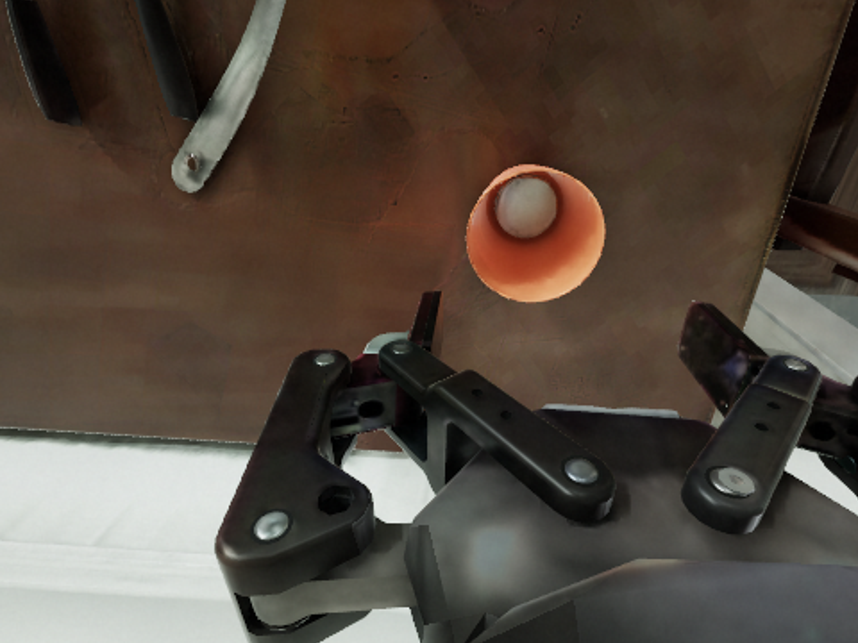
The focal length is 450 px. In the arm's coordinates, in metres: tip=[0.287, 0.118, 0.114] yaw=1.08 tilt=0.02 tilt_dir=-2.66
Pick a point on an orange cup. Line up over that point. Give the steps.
Orange cup: at (492, 247)
Spot straight below the gripper: (525, 207)
Gap right in the image ≈ -0.021 m
Gap up in the image ≈ -0.024 m
Image right, in the arm's axes = (cos(yaw), sin(yaw)) = (cos(1.08), sin(1.08)) = (0.471, 0.882)
Image up, in the arm's axes = (-sin(yaw), cos(yaw)) = (-0.882, 0.471)
Move = gap right × image right + gap up × image up = -0.021 × (0.471, 0.882) + (-0.024) × (-0.882, 0.471) = (0.011, -0.030) m
New position = tip + move = (0.287, 0.118) + (0.011, -0.030) = (0.298, 0.088) m
Length of the move = √(0.011² + (-0.030)²) = 0.032 m
Lined up already (within 0.02 m)? 0.032 ≥ 0.02, so no
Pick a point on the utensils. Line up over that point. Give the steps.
Utensils: at (25, 24)
Spot straight below the gripper: (525, 207)
Gap right in the image ≈ -0.314 m
Gap up in the image ≈ 0.100 m
Image right, in the arm's axes = (cos(yaw), sin(yaw)) = (cos(1.08), sin(1.08)) = (0.471, 0.882)
Image up, in the arm's axes = (-sin(yaw), cos(yaw)) = (-0.882, 0.471)
Move = gap right × image right + gap up × image up = -0.314 × (0.471, 0.882) + 0.100 × (-0.882, 0.471) = (-0.236, -0.230) m
New position = tip + move = (0.287, 0.118) + (-0.236, -0.230) = (0.051, -0.112) m
Length of the move = √((-0.236)² + (-0.230)²) = 0.330 m
Lined up already (within 0.02 m)? 0.330 ≥ 0.02, so no
